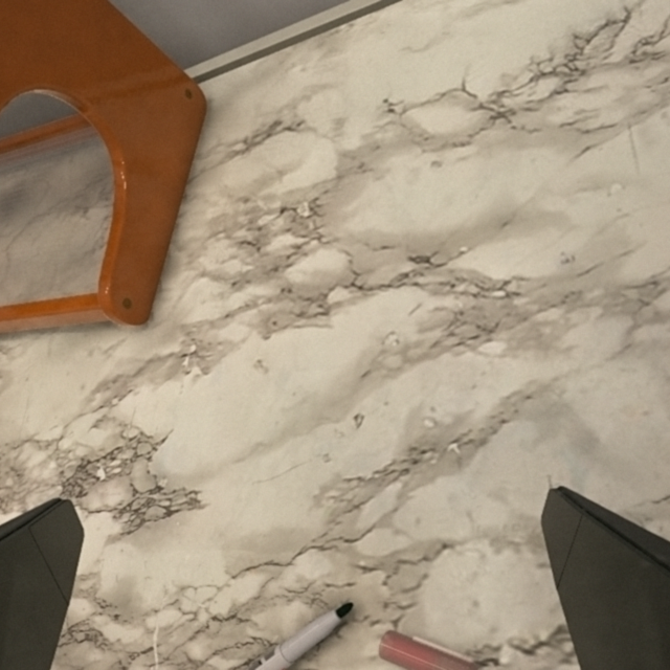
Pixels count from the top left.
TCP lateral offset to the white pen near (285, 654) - Left by 3.1 cm.
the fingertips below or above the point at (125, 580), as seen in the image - Above.
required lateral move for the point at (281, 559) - Left.
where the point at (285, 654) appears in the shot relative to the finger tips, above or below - Below.
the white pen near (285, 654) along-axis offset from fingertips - 7.2 cm.
